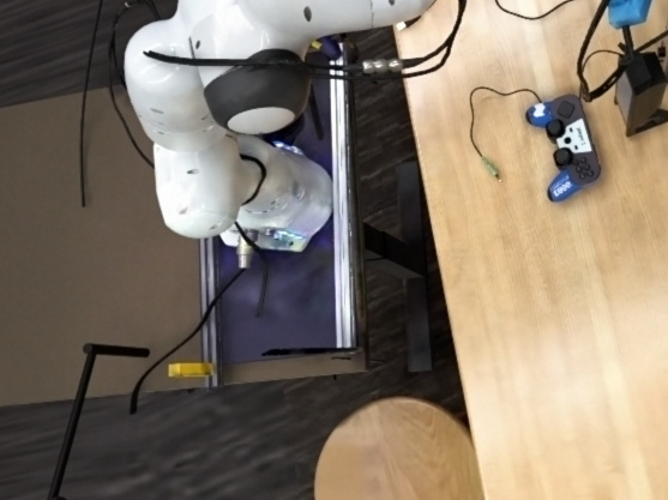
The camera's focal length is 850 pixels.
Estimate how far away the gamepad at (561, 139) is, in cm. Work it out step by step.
Physical span ≈ 14.2 cm
Endpoints: (550, 100), (576, 191)
Span in the image = sqrt((576 - 550)^2 + (191 - 100)^2) = 95 px
Depth = focal length * physical span / span in the image = 850 * 14.2 / 95 = 127.1 cm
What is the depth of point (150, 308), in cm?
156.6
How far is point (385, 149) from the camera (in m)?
2.42
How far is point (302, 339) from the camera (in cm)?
145.9
